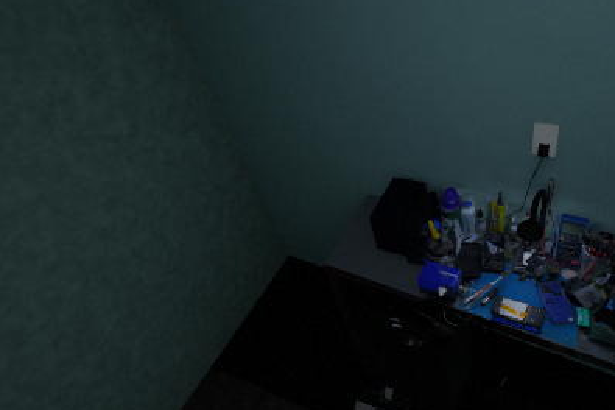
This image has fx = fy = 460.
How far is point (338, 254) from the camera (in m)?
1.82
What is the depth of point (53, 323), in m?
1.64
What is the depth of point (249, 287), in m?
2.62
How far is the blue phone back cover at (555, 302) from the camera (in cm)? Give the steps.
True size ≈ 17.0 cm
Opposite edges: (545, 279), (565, 324)
Size in pixels = √((565 − 545)² + (324 − 279)²) = 49 px
Depth = focal length × true size / size in pixels = 460 × 17.0 / 49 = 159.6 cm
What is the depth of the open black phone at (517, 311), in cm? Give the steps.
True size ≈ 16.8 cm
Opposite edges: (492, 304), (544, 320)
Size in pixels = √((544 − 492)² + (320 − 304)²) = 54 px
Depth = focal length × true size / size in pixels = 460 × 16.8 / 54 = 143.1 cm
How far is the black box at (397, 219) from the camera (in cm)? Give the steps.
True size ≈ 29.7 cm
Opposite edges: (383, 249), (417, 180)
Size in pixels = √((417 − 383)² + (249 − 180)²) = 77 px
Depth = focal length × true size / size in pixels = 460 × 29.7 / 77 = 177.4 cm
